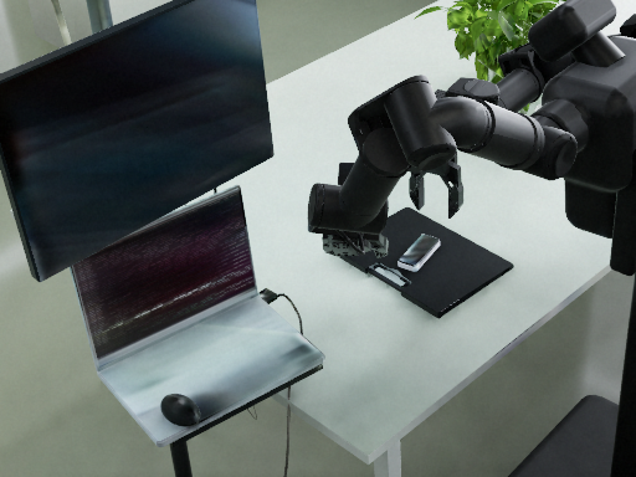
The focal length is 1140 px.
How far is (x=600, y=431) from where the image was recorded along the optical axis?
108.06 inches

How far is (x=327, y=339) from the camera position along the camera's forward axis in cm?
233.0

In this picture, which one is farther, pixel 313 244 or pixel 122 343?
pixel 313 244

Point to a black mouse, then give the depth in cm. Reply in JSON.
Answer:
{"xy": [179, 404], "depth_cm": 196.0}

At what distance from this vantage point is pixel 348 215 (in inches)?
73.30

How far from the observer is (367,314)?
2385mm

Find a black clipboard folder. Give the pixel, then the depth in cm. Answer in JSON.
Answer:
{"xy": [471, 266], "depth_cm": 247.0}

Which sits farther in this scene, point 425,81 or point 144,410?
point 144,410

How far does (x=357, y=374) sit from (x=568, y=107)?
26.71 inches

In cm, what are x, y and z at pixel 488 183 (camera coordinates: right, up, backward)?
(41.4, 13.4, -275.1)

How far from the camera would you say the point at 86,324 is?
2.029 metres

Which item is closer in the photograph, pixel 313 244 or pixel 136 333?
pixel 136 333

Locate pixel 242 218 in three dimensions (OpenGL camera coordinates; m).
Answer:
(-0.142, 0.039, -2.148)

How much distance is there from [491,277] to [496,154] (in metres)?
0.699

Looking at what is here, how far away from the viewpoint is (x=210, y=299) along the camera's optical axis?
7.135 ft

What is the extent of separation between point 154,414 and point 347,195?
1.731 ft

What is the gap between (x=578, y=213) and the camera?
6.910 feet

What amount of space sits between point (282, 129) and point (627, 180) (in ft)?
4.064

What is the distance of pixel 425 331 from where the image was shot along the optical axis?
2331 mm

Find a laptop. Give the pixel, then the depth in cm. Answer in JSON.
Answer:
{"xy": [181, 313], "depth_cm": 214.6}
